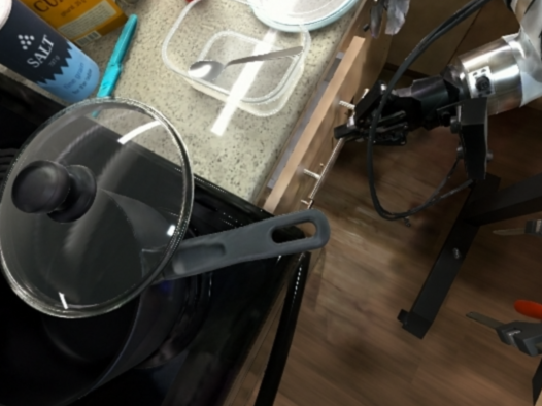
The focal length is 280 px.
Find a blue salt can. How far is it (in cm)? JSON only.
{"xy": [20, 37], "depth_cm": 35.3}
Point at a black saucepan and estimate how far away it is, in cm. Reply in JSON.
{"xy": [6, 344], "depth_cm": 27.1}
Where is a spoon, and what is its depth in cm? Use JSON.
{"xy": [201, 69], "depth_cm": 42.4}
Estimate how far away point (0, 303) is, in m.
0.283
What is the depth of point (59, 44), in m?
0.399
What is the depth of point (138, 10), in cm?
48.2
